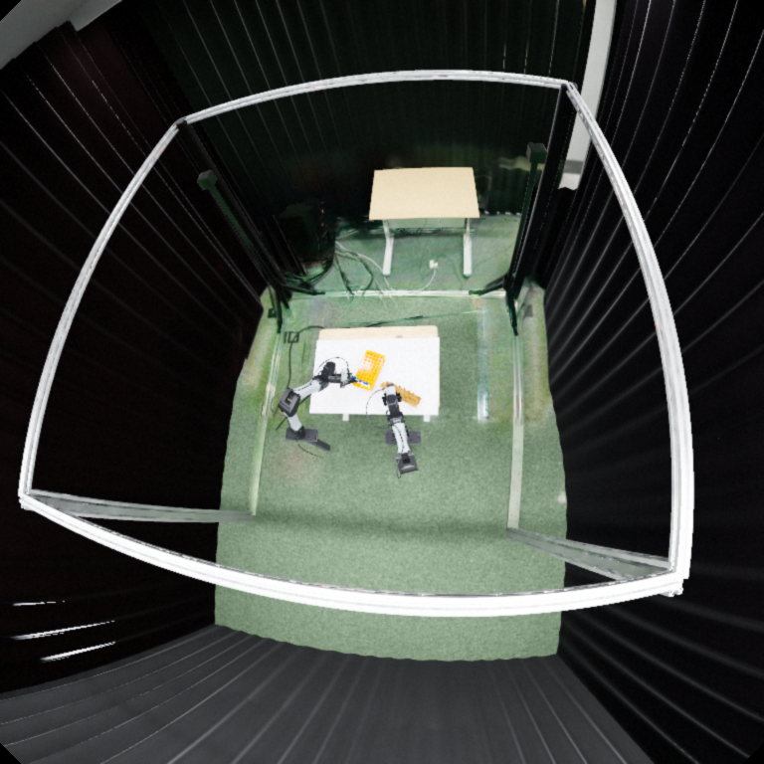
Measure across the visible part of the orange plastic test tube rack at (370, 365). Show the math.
Real size: about 24.4 cm
Edges: (361, 388), (376, 353)
Apparent size = sqrt((376 - 361)^2 + (388 - 353)^2) = 38 px
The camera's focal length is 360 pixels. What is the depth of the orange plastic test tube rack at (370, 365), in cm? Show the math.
Distance from the camera = focal length * real size / apparent size = 360 * 24.4 / 38 = 231.2 cm
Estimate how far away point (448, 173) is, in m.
2.548
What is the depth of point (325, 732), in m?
1.138
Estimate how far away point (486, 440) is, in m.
2.572
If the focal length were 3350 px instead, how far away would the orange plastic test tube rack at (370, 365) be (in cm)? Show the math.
Distance from the camera = focal length * real size / apparent size = 3350 * 24.4 / 38 = 2151.1 cm
